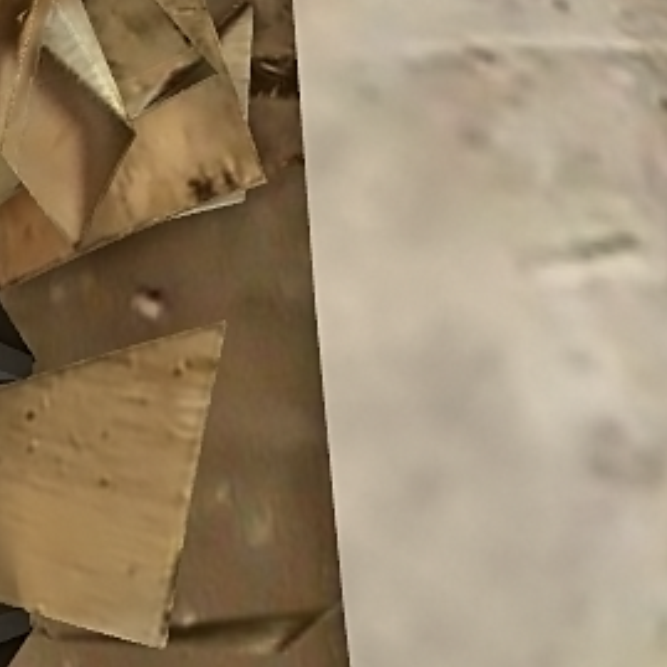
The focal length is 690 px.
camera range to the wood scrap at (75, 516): 14.0 cm
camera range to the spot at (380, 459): 16.7 cm
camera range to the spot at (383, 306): 17.6 cm
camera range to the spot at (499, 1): 19.8 cm
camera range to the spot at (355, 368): 17.3 cm
